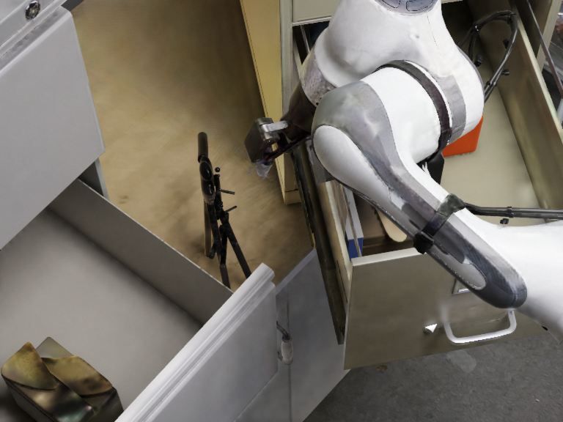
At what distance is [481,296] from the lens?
105.4cm

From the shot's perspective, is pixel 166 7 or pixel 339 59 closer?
pixel 339 59

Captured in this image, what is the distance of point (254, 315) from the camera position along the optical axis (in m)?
1.430

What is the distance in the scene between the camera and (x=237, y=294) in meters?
1.386

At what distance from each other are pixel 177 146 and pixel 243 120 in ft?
0.394

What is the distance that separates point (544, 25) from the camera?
5.205ft

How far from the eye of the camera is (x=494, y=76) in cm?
116.6

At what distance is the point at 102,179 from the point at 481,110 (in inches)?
24.70

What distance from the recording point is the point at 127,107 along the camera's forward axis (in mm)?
1961

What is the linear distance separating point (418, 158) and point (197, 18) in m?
1.049

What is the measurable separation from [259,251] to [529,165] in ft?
1.422

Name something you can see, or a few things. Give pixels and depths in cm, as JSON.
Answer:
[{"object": "small black tripod", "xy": [212, 211], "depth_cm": 165.5}]

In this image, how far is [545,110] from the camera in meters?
1.588

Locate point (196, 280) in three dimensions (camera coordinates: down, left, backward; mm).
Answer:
(93, 115, -1564)

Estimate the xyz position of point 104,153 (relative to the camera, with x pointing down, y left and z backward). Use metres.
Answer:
(-0.095, 0.292, -1.913)

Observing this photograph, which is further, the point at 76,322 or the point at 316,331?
the point at 316,331

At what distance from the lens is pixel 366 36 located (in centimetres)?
109.7

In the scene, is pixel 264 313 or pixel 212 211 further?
pixel 212 211
